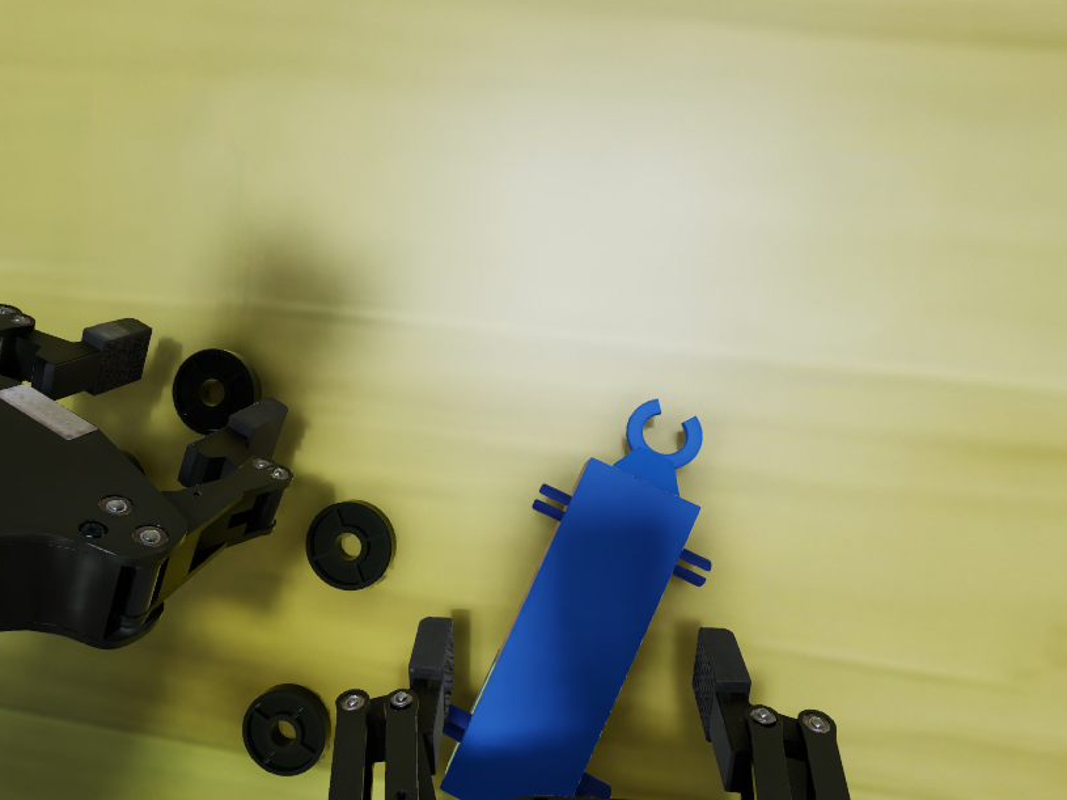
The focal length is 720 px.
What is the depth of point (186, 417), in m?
0.224
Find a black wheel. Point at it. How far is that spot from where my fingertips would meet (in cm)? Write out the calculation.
Where the fingertips would meet: pixel (573, 660), depth ≈ 17.6 cm
Black wheel: pixel (200, 373), depth ≈ 22.2 cm
Forward = object depth - fingertip depth = 22.2 - 17.6 = 4.6 cm
Right of the fingertips ≈ -10.8 cm
Down from the fingertips ≈ -7.3 cm
Distance = √(forward² + right² + down²) = √(4.6² + (-10.8)² + (-7.3)²) = 13.8 cm
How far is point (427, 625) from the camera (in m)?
0.175
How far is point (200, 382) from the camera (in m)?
0.222
